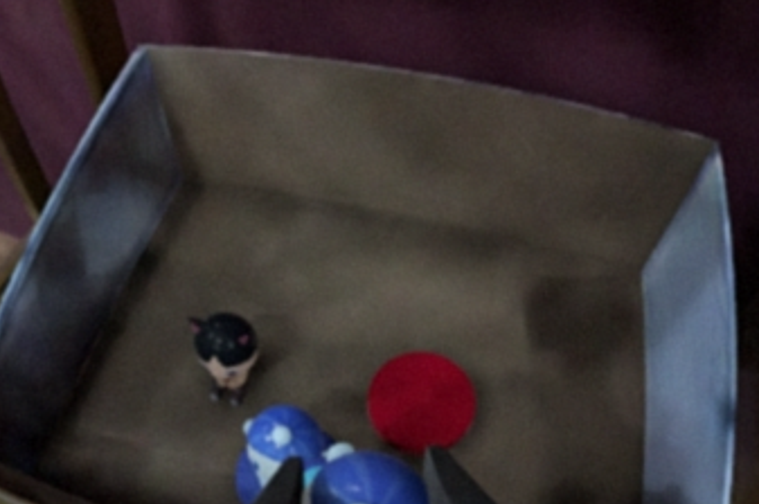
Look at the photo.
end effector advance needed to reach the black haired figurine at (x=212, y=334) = 10.3 cm
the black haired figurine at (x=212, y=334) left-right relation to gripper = Left
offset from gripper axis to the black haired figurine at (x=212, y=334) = Left by 5.3 cm / down by 3.0 cm
